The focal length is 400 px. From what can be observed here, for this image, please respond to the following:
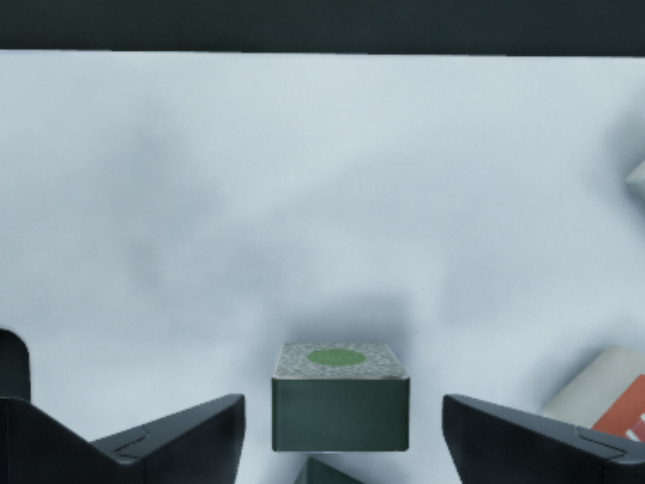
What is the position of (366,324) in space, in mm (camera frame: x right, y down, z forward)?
(16, 30, 142)

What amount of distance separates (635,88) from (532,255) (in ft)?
0.22

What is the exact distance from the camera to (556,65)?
145mm

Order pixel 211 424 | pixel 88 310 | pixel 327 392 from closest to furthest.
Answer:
pixel 211 424, pixel 327 392, pixel 88 310

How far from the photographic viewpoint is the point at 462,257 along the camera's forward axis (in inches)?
5.64

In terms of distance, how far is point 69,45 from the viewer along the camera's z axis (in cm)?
14.7

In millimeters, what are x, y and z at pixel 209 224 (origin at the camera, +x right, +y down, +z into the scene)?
(-40, -6, 141)

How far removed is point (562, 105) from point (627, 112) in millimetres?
23

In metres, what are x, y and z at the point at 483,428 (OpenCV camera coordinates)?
(0.032, 0.038, 0.078)

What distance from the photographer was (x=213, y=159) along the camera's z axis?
0.14 metres

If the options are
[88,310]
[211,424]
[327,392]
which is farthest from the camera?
[88,310]

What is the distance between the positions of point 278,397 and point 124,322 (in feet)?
0.23

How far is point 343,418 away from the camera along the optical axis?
4.05 inches

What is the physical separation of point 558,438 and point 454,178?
0.10 meters

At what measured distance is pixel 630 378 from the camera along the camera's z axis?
0.409 ft

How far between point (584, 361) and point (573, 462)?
0.348 ft

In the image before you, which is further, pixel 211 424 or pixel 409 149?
pixel 409 149

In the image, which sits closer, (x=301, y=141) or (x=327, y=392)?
(x=327, y=392)

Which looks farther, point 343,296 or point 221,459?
point 343,296

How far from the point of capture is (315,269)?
0.14 metres

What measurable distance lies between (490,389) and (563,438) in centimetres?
8.8

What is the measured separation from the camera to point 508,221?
5.67 inches

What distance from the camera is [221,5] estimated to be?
14.9cm
